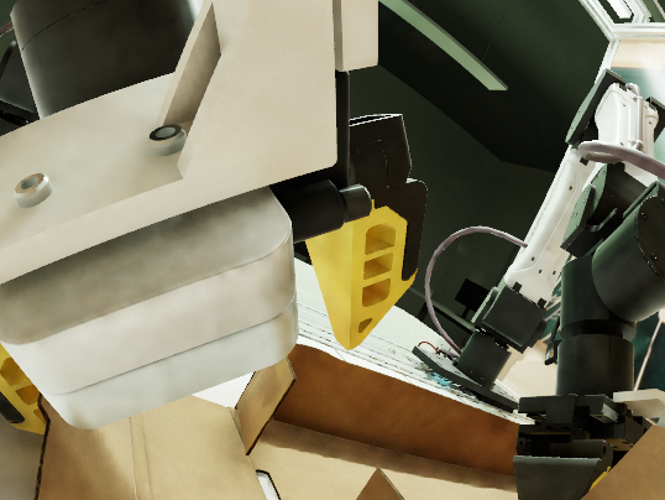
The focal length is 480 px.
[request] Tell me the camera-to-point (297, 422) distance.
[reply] 24.8 centimetres
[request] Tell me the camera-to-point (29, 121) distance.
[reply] 33.1 centimetres
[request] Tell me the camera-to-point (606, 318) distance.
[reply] 27.8 centimetres
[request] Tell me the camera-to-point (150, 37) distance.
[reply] 10.5 centimetres
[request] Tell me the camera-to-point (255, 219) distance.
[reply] 6.2 centimetres
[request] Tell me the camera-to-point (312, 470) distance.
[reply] 20.8 centimetres
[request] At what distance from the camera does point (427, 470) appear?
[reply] 27.9 centimetres
